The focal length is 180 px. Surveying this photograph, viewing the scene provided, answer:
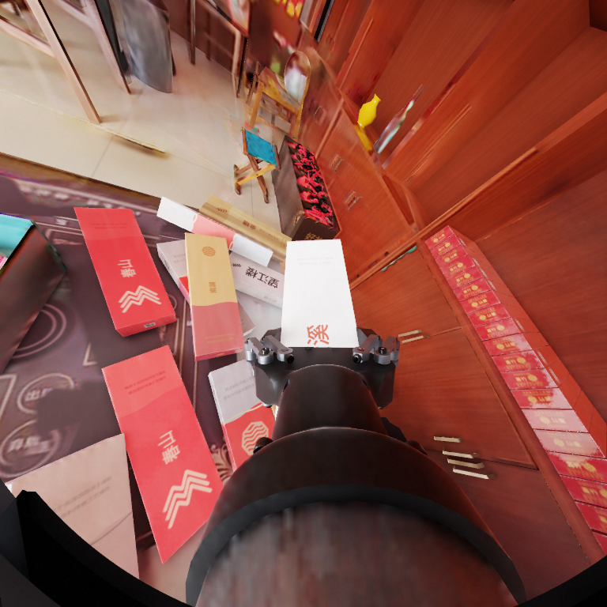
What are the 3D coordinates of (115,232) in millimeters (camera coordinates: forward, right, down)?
(379, -399, -151)

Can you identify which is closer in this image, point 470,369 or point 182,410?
point 182,410

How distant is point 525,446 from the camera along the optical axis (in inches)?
19.58

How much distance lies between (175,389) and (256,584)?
1.256ft

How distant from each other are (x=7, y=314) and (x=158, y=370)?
0.701ft

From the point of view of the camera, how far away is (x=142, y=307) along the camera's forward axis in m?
0.346

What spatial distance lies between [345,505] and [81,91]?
185.7 cm

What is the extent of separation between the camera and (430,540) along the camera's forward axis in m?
0.028

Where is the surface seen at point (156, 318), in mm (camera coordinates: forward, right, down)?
(349, -289, 30)

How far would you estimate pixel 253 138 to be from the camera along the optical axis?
1293 mm

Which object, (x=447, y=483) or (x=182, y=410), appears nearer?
(x=447, y=483)

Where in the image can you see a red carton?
[183, 450]

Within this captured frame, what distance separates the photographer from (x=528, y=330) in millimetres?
574

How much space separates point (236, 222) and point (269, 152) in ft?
3.771

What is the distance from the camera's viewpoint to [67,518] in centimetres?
19.8

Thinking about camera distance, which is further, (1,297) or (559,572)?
(559,572)

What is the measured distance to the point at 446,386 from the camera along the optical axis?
65.9 centimetres

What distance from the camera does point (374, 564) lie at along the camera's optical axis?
0.025 meters
